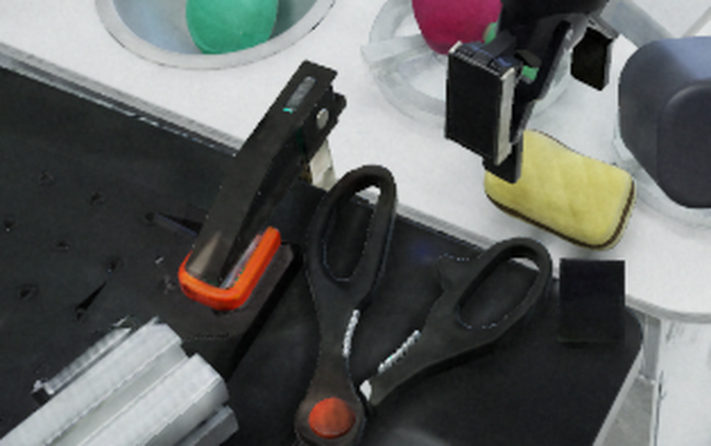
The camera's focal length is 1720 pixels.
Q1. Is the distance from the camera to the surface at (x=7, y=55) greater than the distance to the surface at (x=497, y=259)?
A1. yes

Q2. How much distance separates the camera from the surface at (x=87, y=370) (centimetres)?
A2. 61.6

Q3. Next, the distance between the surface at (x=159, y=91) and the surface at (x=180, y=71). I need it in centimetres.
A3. 2.0

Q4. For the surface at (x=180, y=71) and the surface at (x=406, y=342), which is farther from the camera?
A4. surface at (x=180, y=71)

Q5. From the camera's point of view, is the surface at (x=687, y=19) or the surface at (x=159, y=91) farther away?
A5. surface at (x=159, y=91)

